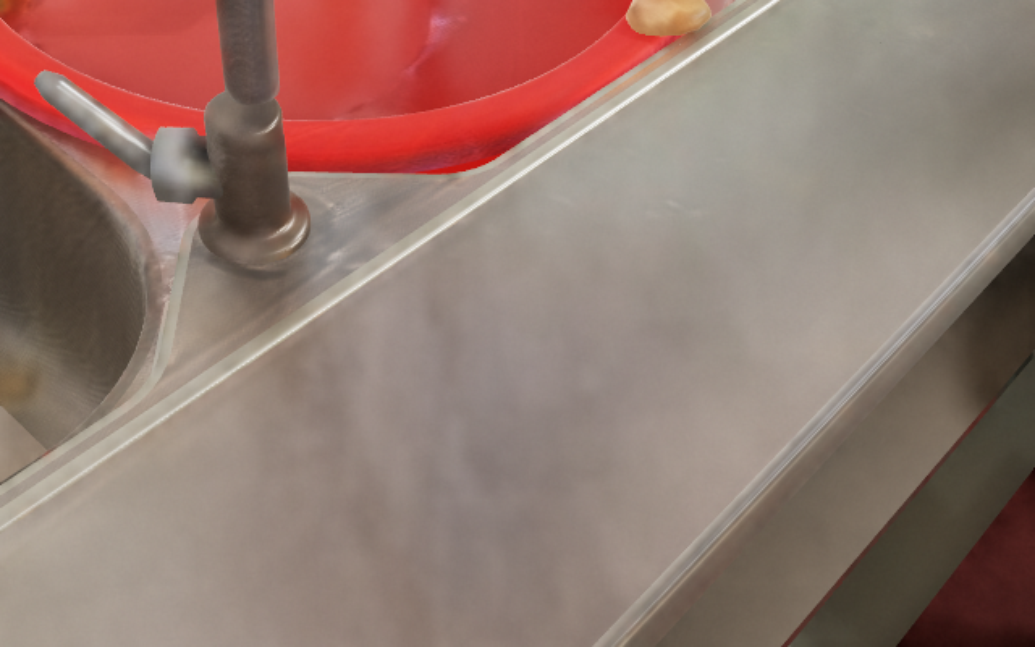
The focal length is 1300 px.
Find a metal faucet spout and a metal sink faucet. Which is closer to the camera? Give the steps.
Metal faucet spout: pixel (253, 46), depth ≈ 40.3 cm
Metal sink faucet: pixel (257, 186), depth ≈ 44.7 cm
Compare the depths: 40.3 < 44.7
Closer to the camera: metal faucet spout
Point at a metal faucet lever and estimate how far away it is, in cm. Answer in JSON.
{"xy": [177, 172], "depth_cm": 44.2}
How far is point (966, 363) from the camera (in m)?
1.196
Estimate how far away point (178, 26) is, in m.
0.635
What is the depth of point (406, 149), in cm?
52.7
